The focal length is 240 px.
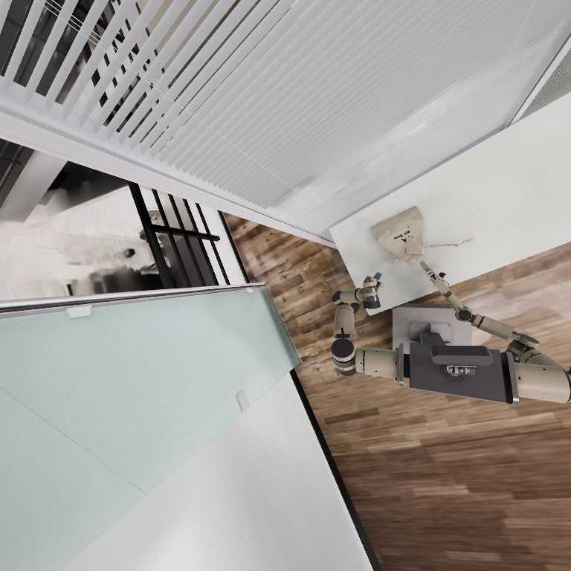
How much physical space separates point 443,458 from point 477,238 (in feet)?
6.233

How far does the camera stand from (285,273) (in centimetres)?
258.1

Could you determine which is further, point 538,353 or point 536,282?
point 536,282

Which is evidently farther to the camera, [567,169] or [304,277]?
[304,277]

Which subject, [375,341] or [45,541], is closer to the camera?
[45,541]

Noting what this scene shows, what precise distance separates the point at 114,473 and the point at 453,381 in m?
1.370

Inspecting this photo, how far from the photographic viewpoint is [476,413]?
192.5 cm

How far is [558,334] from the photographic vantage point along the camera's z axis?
169.1cm

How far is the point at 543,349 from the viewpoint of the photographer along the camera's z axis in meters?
1.731

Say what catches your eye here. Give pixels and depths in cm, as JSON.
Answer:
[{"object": "beige cloth drawstring bag", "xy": [403, 236], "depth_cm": 134.8}]

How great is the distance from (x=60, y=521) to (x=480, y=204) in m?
2.153

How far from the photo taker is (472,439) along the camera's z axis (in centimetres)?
194.5

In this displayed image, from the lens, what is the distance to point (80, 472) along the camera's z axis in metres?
0.910

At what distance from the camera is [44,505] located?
0.808 m

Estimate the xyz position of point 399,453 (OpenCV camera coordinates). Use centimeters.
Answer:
(102.6, 151.3, 219.1)

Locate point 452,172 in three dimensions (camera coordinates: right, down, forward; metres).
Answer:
(0.872, -0.592, 1.273)

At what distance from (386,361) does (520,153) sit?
117.3 cm

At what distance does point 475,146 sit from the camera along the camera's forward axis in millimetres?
1226
